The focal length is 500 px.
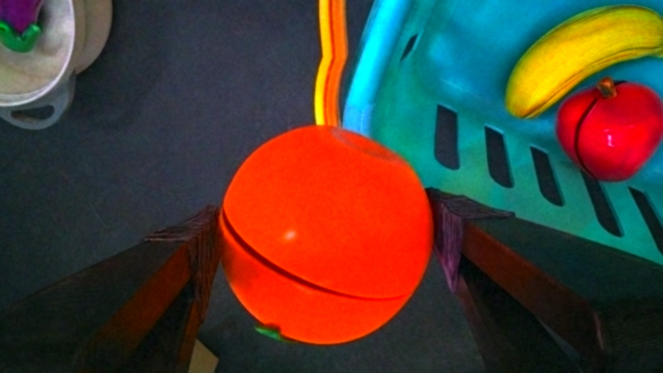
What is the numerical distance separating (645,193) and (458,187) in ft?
0.49

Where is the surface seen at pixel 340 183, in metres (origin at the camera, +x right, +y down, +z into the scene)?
(0.002, -0.001, 0.114)

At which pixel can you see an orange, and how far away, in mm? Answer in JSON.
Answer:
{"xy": [364, 246], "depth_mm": 112}

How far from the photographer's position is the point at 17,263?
1.354ft

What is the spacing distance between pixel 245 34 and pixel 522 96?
0.17m

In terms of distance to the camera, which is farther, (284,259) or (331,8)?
(331,8)

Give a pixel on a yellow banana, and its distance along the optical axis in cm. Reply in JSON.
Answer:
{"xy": [587, 54], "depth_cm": 25.7}

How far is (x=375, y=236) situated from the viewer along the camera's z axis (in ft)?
0.37

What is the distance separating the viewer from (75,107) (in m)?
0.34

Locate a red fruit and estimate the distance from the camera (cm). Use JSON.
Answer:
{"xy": [628, 144], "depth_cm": 25.3}

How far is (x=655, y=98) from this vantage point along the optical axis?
0.840 ft

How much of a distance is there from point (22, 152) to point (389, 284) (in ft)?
1.14

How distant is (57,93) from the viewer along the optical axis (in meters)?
0.29

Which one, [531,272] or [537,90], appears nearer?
[531,272]

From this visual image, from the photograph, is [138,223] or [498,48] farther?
[138,223]

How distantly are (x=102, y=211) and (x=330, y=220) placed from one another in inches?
12.60

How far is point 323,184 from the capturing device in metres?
0.11

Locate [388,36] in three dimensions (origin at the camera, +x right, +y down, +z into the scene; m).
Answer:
(0.020, -0.053, 0.177)

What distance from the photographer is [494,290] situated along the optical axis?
12.2 cm

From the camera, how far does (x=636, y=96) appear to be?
257mm
